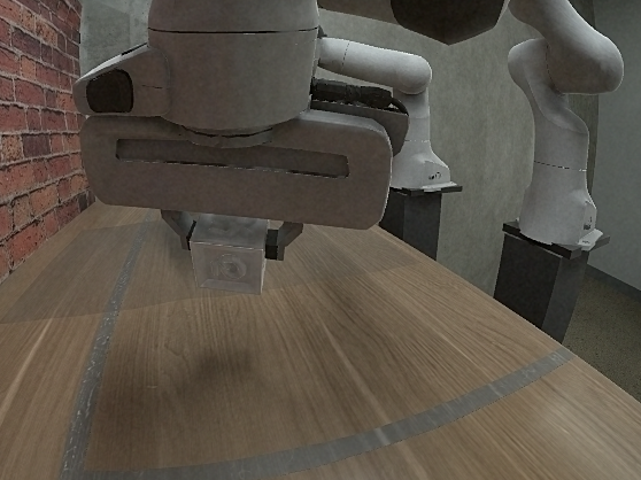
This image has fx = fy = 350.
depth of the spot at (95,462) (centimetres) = 17.4
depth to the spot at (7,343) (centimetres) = 28.4
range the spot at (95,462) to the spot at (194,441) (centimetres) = 7.9
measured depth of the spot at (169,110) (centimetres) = 14.6
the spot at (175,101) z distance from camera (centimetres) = 14.1
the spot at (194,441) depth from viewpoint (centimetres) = 20.8
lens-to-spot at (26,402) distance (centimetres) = 21.0
